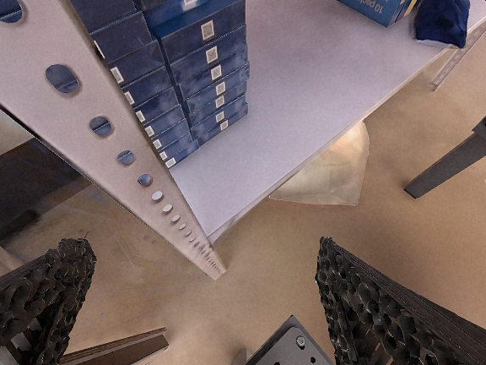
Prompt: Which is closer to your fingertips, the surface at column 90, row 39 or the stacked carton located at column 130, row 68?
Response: surface at column 90, row 39

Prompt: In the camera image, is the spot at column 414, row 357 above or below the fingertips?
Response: below

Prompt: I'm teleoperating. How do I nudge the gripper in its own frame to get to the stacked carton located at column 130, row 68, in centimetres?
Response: left by 7.6 / up by 4.8 / forward by 17.9

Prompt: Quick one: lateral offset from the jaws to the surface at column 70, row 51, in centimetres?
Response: left by 4.1

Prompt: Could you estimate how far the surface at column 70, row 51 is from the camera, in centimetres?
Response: 8.1

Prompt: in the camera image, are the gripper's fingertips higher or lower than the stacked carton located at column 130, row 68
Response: lower

